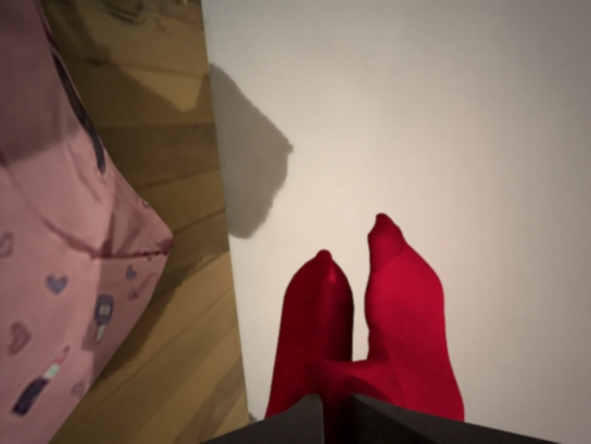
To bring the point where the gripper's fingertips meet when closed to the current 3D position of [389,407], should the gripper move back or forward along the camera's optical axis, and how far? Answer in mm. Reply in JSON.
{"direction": "back", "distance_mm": 30}

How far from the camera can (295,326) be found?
0.227 m

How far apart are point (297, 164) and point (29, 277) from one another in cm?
30.2

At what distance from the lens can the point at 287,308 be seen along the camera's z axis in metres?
0.242

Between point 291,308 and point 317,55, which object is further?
point 317,55

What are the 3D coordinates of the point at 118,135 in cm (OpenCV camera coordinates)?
(-13.2, -6.4, 29.7)

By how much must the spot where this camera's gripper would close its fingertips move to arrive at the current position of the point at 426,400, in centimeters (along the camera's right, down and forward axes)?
(5.5, 3.4, 8.8)

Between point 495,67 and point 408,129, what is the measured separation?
0.297 feet

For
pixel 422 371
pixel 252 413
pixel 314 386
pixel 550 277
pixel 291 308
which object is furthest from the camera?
pixel 252 413

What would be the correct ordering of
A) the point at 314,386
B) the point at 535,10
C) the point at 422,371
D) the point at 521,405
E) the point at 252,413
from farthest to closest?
the point at 252,413 → the point at 521,405 → the point at 535,10 → the point at 422,371 → the point at 314,386

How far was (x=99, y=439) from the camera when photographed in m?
0.283

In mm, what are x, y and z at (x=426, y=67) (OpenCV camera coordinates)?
(124, -146, 379)

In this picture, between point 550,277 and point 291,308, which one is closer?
point 291,308

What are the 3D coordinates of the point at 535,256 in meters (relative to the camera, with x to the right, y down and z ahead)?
(0.235, 0.034, 0.391)

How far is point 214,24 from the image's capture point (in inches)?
16.95

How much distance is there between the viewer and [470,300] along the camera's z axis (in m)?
0.420

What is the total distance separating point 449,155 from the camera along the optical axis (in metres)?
0.392

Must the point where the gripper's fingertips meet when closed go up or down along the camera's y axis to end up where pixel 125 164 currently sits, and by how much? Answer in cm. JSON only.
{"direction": "up", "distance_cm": 9.9}

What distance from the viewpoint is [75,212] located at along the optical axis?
0.664ft

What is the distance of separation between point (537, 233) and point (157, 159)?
0.361 m

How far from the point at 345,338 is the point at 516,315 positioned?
0.271 metres

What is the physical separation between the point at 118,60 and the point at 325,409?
0.951 feet

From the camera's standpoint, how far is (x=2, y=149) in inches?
6.36

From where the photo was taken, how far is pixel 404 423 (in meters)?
0.064

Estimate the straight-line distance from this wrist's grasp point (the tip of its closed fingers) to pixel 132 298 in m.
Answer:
0.187
